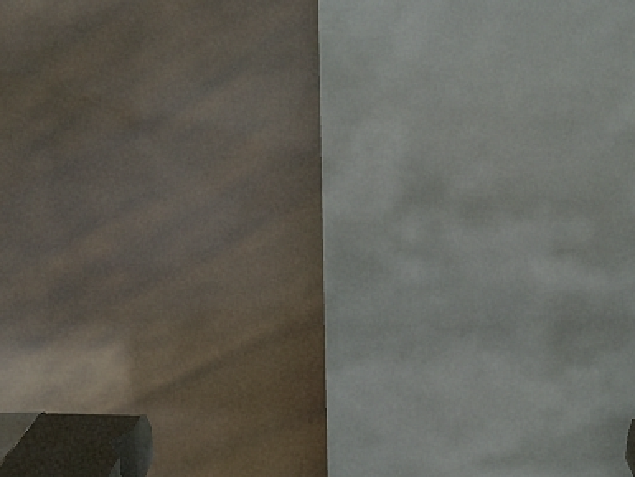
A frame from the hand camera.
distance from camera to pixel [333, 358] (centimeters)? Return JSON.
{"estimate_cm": 10.4}

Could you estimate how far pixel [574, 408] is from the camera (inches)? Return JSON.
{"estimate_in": 4.1}

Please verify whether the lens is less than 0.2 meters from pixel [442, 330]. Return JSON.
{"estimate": true}

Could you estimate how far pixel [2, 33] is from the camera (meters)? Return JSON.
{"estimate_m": 0.098}

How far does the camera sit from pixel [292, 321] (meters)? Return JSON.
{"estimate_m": 0.106}

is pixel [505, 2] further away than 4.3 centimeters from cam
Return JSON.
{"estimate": true}

